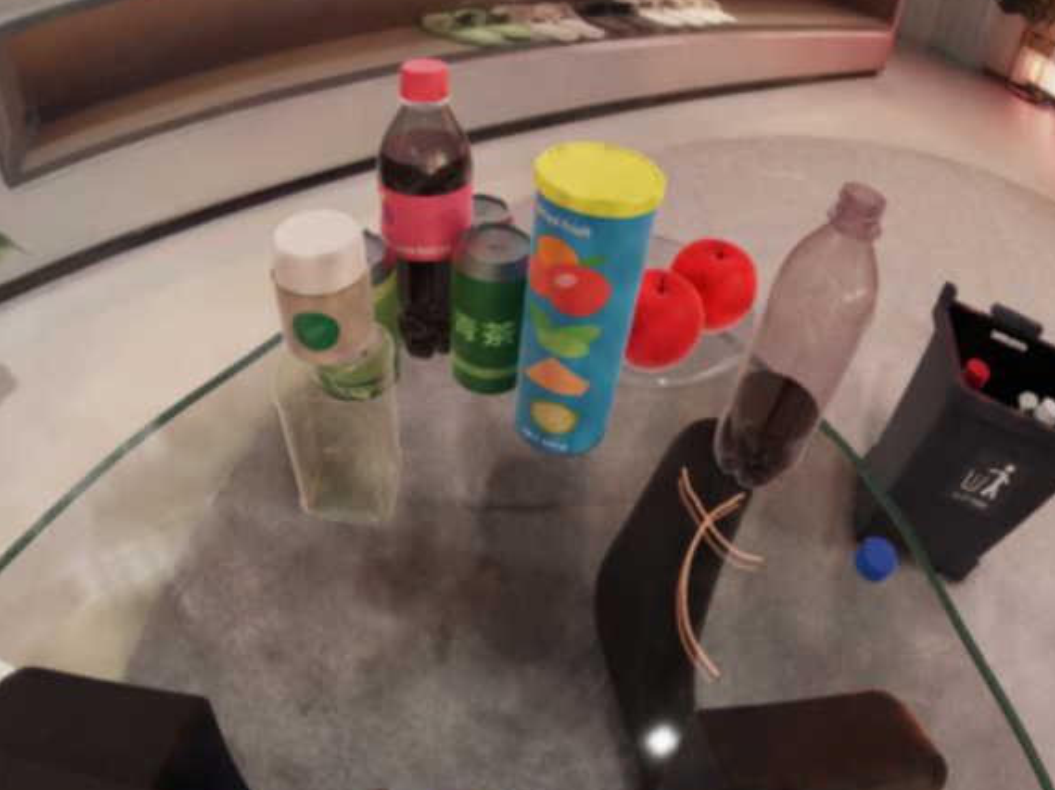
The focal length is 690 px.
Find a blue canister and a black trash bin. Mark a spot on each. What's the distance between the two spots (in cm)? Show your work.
Blue canister: at (571, 395), depth ≈ 43.0 cm
Black trash bin: at (1007, 457), depth ≈ 65.0 cm
Offset across the image ≈ 57.8 cm
Depth offset = 65.0 - 43.0 = 22.0 cm
Distance = √(offset across the image² + depth offset²) = √(57.8² + 22.0²) = 61.8 cm
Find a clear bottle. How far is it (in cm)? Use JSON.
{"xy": [809, 345], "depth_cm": 35.4}
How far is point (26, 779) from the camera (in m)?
0.035
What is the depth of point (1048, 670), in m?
0.698
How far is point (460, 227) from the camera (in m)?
0.452
